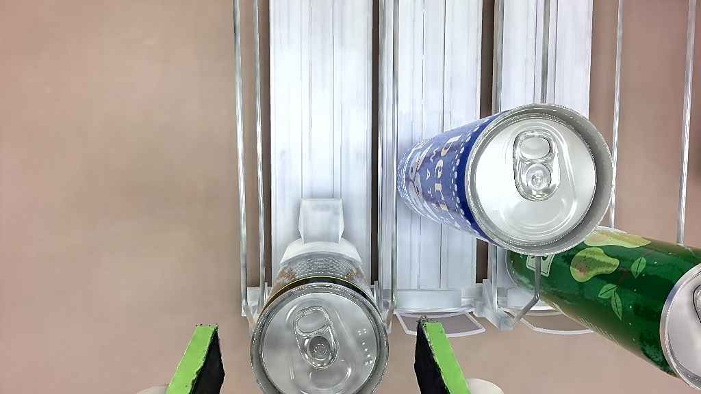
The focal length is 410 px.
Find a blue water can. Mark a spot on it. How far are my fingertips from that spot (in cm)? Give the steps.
Where the fingertips would meet: at (321, 334), depth ≈ 16.1 cm
Blue water can: at (526, 208), depth ≈ 14.1 cm
Forward = object depth - fingertip depth = 14.1 - 16.1 = -2.0 cm
Right of the fingertips ≈ 7.2 cm
Down from the fingertips ≈ -5.0 cm
Straight-line distance = √(forward² + right² + down²) = √((-2.0)² + 7.2² + (-5.0)²) = 9.0 cm
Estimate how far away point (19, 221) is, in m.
0.263
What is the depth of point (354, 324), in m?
0.154
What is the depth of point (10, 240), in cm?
26.3
